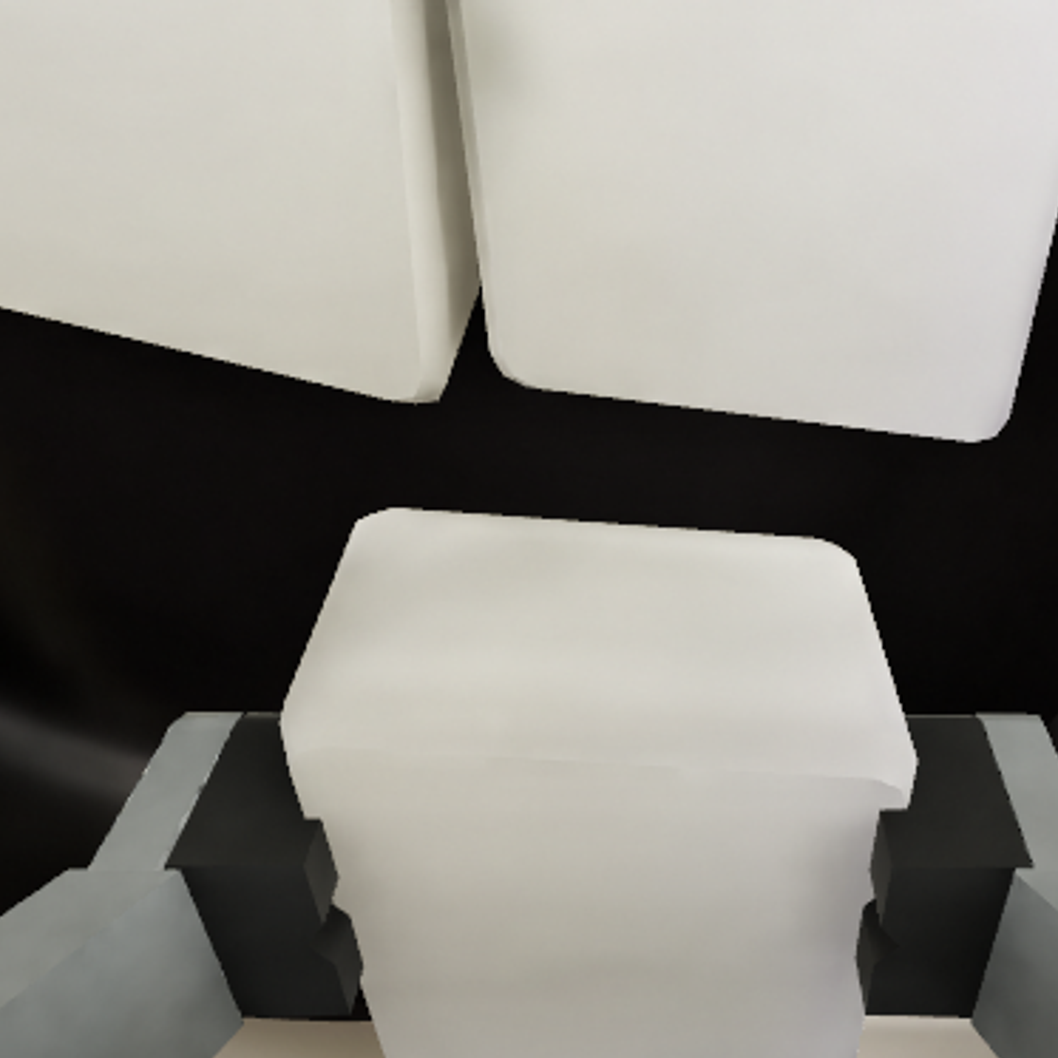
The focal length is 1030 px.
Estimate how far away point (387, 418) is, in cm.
12.3
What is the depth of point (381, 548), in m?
0.085
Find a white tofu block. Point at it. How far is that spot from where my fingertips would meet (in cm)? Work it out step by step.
Where the fingertips would meet: pixel (615, 757), depth ≈ 9.0 cm
White tofu block: pixel (520, 696), depth ≈ 7.2 cm
Forward = object depth − fingertip depth = 7.2 − 9.0 = -1.8 cm
Right of the fingertips ≈ -0.6 cm
Down from the fingertips ≈ -0.7 cm
Total distance = √(forward² + right² + down²) = √((-1.8)² + (-0.6)² + (-0.7)²) = 2.0 cm
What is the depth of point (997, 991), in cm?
7.4
